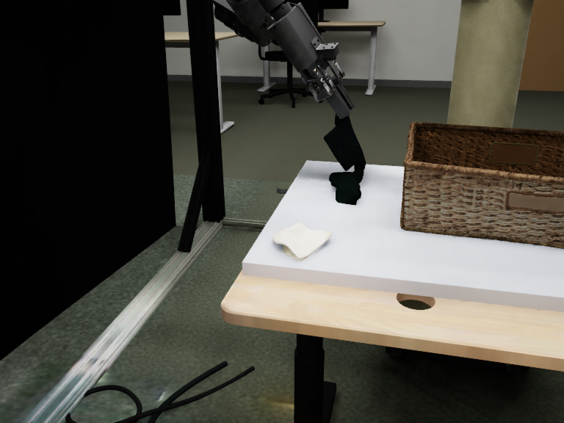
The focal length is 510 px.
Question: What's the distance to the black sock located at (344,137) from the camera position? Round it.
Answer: 39 in from the camera.

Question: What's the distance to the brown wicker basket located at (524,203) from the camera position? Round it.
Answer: 29 in from the camera.

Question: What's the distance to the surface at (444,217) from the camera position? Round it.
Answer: 31 in from the camera.

